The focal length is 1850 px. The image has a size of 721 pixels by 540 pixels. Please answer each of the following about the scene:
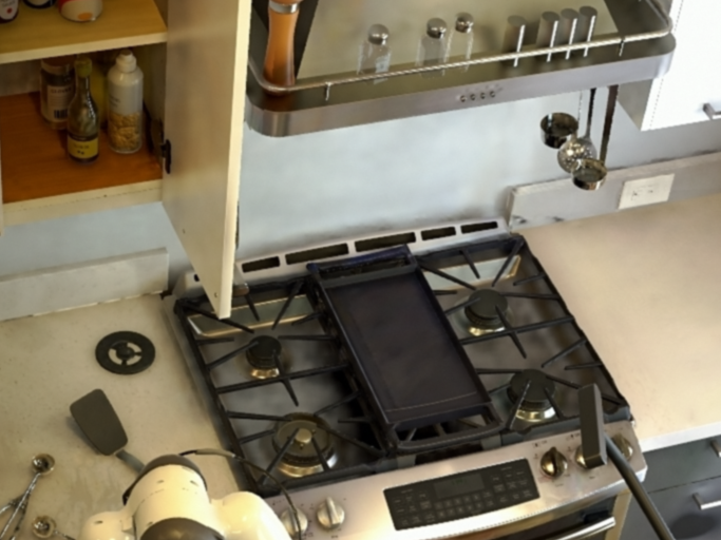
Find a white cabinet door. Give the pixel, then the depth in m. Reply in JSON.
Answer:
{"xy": [208, 204], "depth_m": 2.925}

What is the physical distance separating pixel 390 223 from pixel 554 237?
0.37m

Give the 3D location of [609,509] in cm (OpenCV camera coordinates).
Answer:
(48.9, 47.1, 363.7)

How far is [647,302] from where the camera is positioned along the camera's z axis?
12.691ft

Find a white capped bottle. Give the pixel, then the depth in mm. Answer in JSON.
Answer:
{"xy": [132, 108], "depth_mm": 3137}

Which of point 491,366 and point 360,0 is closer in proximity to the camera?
point 360,0

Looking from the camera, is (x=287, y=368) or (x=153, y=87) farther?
(x=287, y=368)

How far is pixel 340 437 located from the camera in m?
3.45

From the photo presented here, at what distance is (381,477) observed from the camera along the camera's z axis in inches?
134.19

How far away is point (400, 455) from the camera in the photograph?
11.258ft

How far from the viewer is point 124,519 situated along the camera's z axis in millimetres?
2681

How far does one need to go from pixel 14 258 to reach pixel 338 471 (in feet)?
2.51

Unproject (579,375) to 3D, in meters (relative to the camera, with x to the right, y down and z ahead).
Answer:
(0.438, 0.213, 3.712)

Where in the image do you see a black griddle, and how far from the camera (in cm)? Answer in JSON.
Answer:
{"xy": [385, 311], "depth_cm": 367.8}

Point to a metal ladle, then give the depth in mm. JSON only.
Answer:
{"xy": [584, 170], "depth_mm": 3525}

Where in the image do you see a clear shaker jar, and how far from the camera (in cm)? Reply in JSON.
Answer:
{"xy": [371, 52], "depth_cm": 294.1}

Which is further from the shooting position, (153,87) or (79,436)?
(79,436)

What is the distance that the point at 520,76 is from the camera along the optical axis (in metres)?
3.04

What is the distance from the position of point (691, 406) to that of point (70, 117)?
1.37m

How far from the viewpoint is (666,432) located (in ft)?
11.81

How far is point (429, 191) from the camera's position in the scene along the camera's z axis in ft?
12.70

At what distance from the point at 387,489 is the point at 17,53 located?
1077 millimetres
